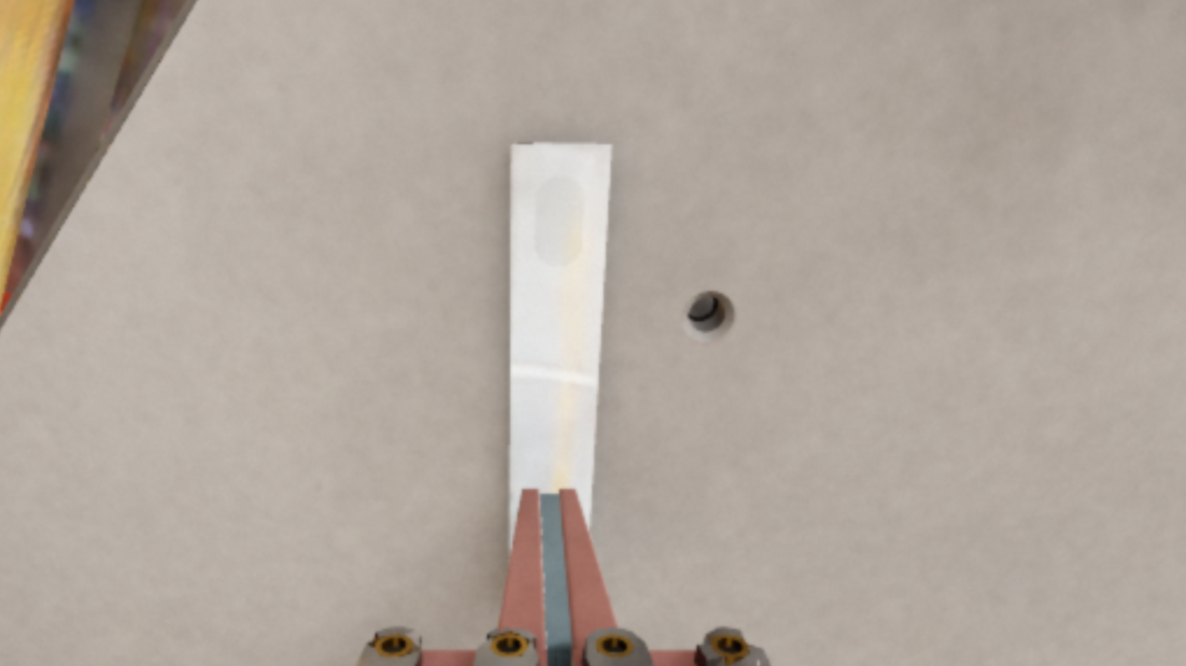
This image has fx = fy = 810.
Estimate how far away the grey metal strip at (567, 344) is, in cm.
19.6
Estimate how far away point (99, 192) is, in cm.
18.2
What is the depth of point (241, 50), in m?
0.169
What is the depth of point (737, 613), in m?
0.235
